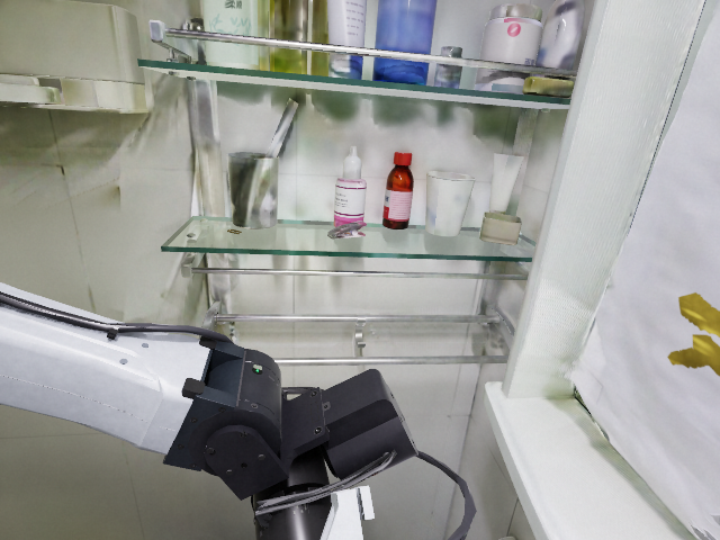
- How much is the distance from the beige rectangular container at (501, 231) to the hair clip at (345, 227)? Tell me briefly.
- It comes to 8.2 inches.
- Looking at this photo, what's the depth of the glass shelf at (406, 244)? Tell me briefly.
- The glass shelf at (406, 244) sits about 19.6 inches away.
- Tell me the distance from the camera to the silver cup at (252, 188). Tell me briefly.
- Approximately 19.0 inches.
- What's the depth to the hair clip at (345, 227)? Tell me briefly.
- 19.7 inches.
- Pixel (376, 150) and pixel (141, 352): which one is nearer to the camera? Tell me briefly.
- It's pixel (141, 352).
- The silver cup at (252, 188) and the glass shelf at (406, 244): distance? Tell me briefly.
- About 8.1 inches.
